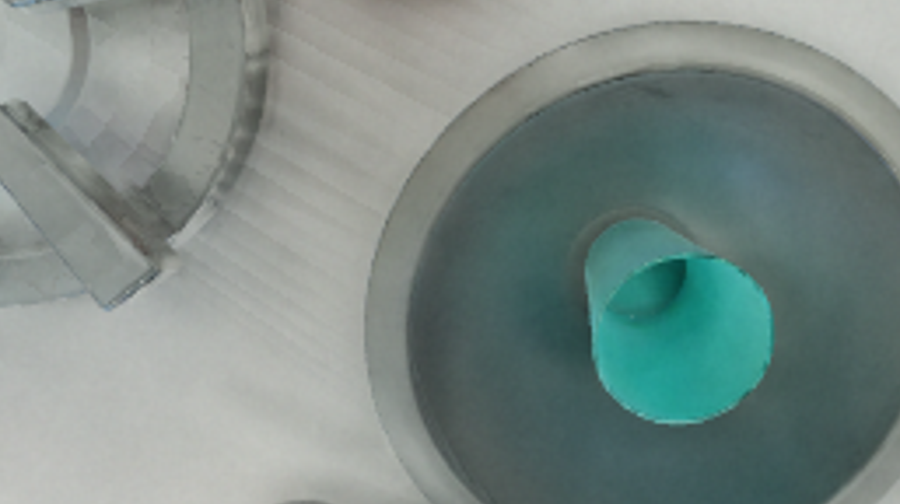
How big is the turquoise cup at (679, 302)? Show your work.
Real size ≈ 5.2 cm
Opposite edges: (679, 234), (679, 422)
Size in pixels = 422 − 234 = 188 px
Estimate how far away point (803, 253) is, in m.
0.212
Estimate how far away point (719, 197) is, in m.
0.221
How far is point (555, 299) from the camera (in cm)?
23.3
